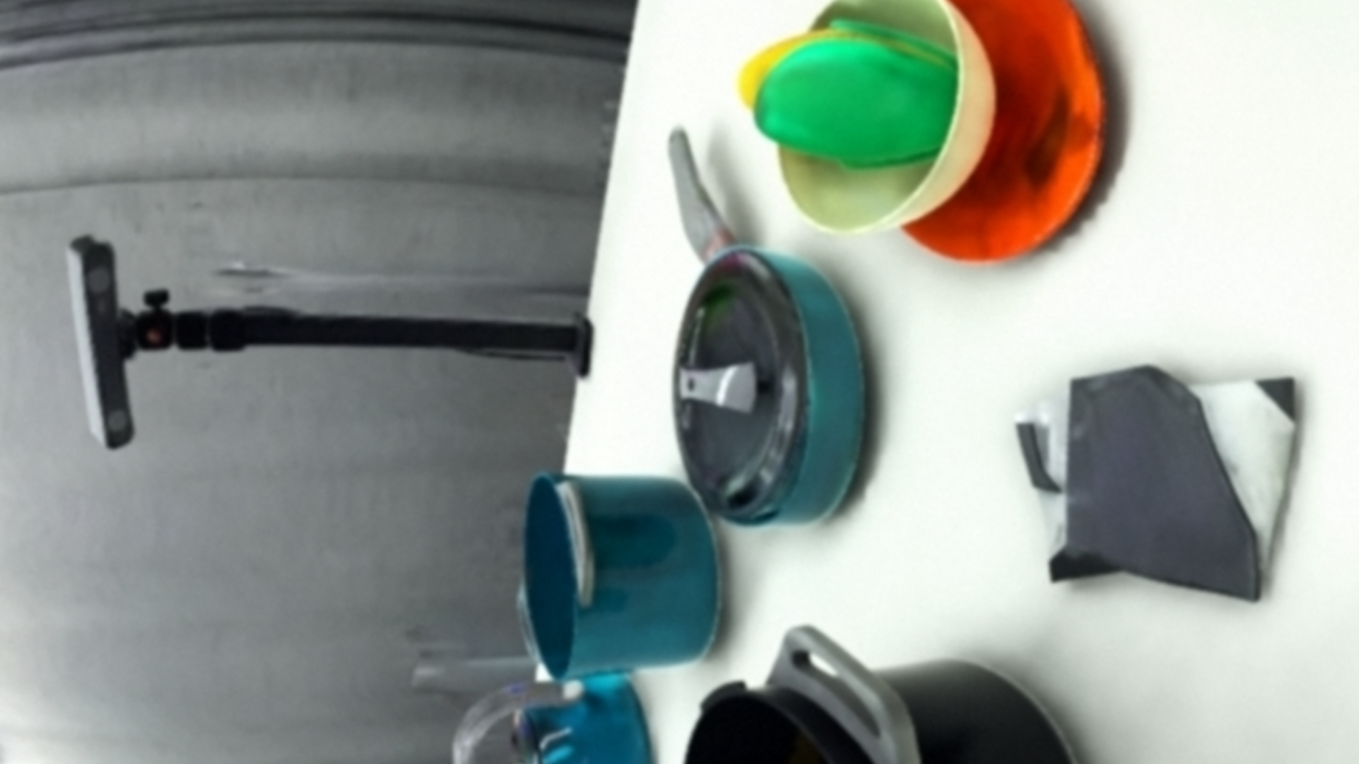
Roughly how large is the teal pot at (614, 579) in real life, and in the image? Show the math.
Real size ≈ 10.3 cm
Edge pixels: (619, 475), (619, 674)
Size in the image = 674 − 475 = 199 px
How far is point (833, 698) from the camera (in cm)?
15.8
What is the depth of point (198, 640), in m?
1.254
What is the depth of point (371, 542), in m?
1.200
